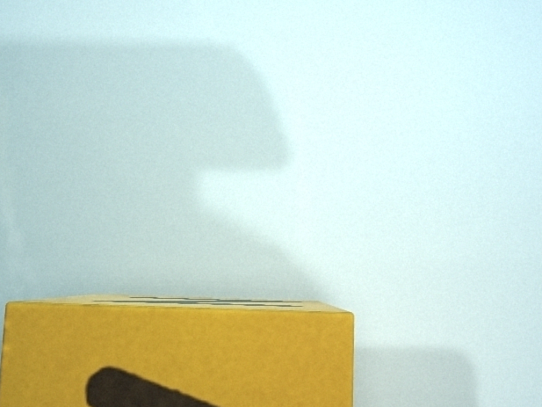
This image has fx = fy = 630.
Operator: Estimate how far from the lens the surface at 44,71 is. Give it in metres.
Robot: 0.145 m.
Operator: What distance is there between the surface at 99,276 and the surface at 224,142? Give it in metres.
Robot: 0.040 m.
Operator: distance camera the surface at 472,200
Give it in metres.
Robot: 0.144 m.
